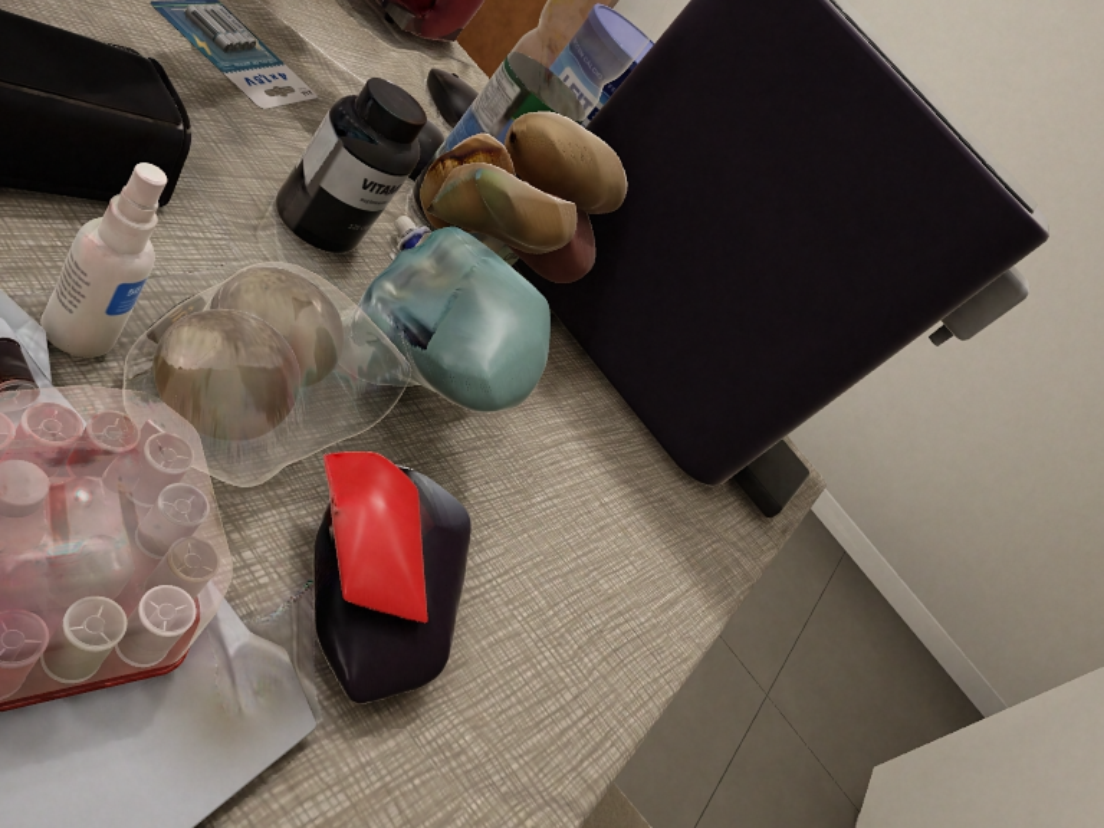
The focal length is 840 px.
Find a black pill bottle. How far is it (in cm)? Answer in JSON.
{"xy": [324, 201], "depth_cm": 59.3}
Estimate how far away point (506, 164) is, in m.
0.592
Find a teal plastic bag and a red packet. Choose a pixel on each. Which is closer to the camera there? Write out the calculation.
Teal plastic bag: at (490, 367), depth ≈ 48.7 cm
Red packet: at (383, 575), depth ≈ 41.6 cm
Comparison: 41.6 < 48.7
Closer: red packet
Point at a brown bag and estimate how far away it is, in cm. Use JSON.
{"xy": [548, 190], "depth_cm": 63.0}
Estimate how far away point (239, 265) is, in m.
0.558
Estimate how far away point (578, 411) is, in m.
0.716
